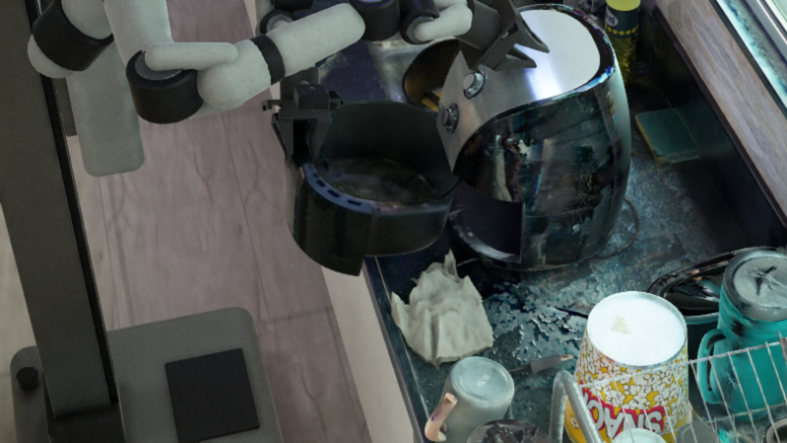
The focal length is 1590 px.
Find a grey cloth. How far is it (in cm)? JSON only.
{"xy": [433, 320], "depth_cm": 221.7}
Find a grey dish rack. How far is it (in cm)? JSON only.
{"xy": [575, 397], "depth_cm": 184.2}
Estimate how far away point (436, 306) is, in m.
2.232
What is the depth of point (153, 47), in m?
1.929
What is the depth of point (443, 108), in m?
2.288
